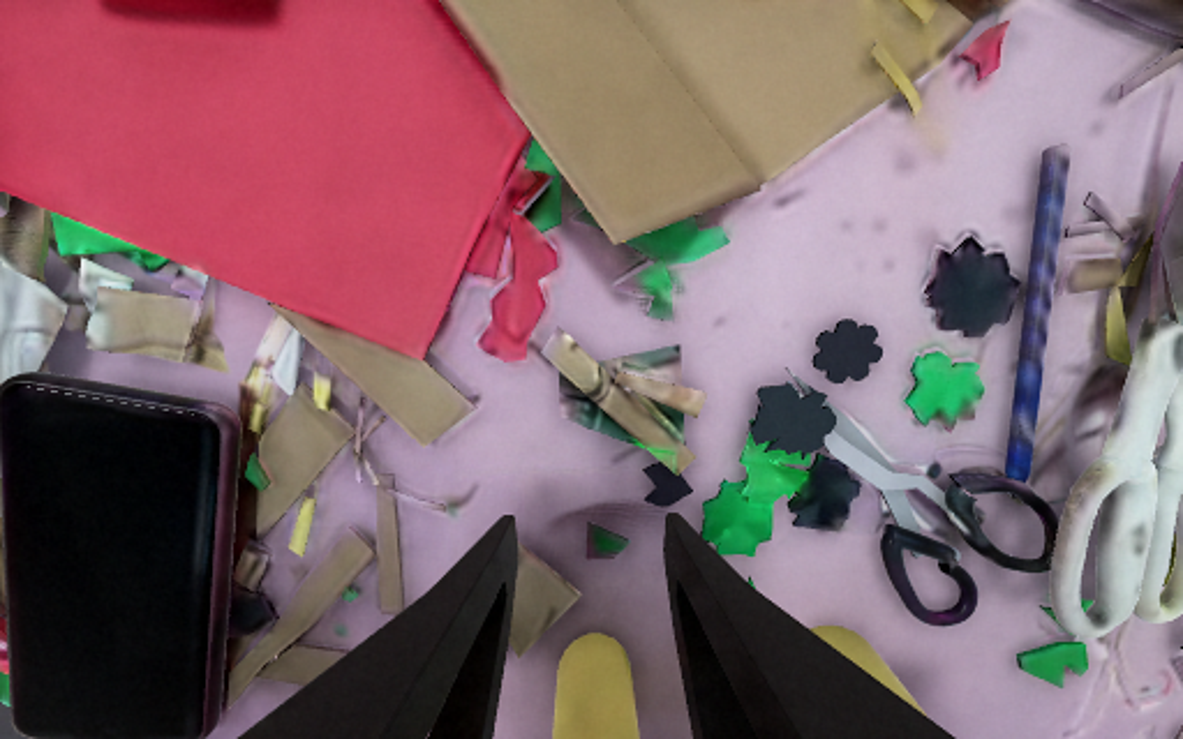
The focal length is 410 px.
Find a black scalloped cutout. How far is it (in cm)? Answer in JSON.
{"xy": [960, 282], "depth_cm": 17.3}
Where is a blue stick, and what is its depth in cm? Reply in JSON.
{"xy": [1045, 232], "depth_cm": 16.6}
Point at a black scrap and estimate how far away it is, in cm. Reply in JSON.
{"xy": [668, 483], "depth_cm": 18.5}
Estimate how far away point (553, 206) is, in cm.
16.9
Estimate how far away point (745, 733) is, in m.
0.07
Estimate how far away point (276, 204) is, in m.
0.16
